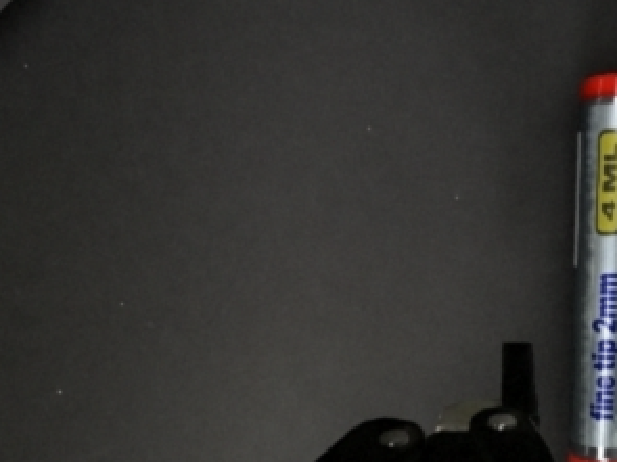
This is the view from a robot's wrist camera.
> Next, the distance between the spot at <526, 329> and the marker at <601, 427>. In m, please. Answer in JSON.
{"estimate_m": 0.034}
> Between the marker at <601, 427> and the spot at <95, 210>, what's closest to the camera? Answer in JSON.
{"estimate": "marker at <601, 427>"}
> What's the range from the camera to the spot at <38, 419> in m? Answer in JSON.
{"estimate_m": 0.216}
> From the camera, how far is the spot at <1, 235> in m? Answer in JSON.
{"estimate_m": 0.218}
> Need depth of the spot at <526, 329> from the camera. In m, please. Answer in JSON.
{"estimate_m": 0.182}
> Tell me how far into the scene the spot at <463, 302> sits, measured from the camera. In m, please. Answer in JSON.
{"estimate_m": 0.187}
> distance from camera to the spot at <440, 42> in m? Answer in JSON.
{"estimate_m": 0.189}
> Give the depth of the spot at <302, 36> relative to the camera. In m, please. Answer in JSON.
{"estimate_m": 0.198}
